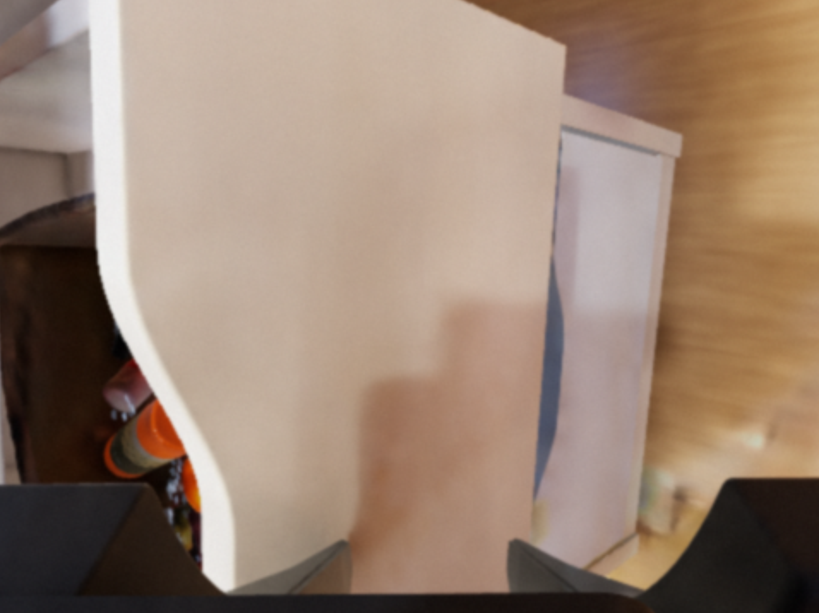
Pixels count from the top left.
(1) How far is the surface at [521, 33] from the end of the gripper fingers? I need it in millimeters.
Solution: 152
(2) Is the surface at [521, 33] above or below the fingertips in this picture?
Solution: above
